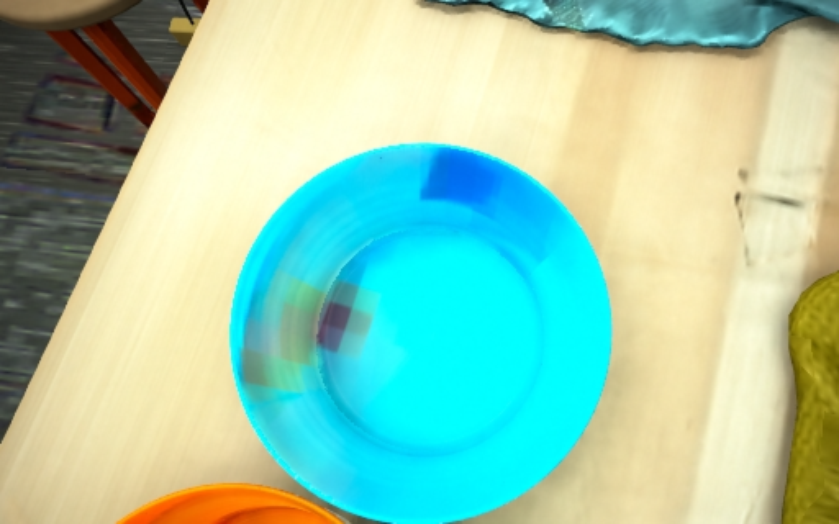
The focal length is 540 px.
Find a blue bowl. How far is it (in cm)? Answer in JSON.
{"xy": [380, 279], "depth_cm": 21.9}
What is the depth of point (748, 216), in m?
0.22
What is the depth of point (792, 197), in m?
0.22
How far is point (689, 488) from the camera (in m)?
0.20
